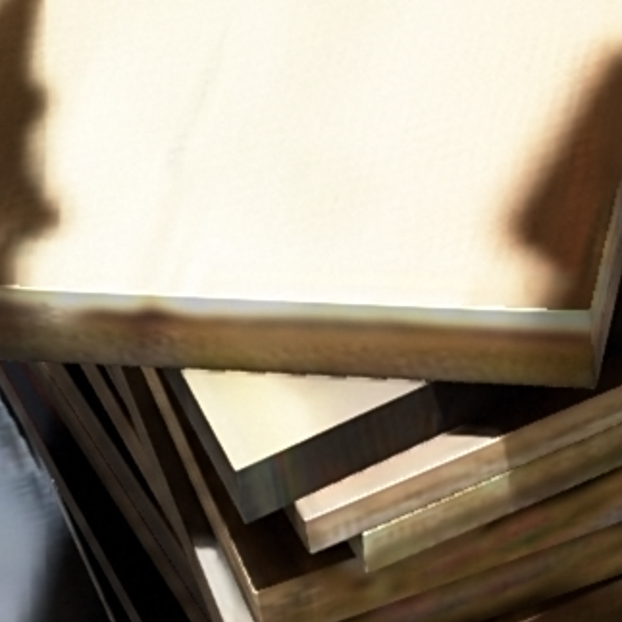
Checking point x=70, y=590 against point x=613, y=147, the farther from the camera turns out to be point x=70, y=590.
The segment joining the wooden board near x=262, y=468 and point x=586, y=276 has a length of 2 inches.
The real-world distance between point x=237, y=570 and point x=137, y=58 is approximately 3 inches.
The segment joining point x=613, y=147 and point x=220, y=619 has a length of 4 inches.
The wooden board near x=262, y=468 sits 19 inches from the camera.
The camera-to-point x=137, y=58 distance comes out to 21 inches.
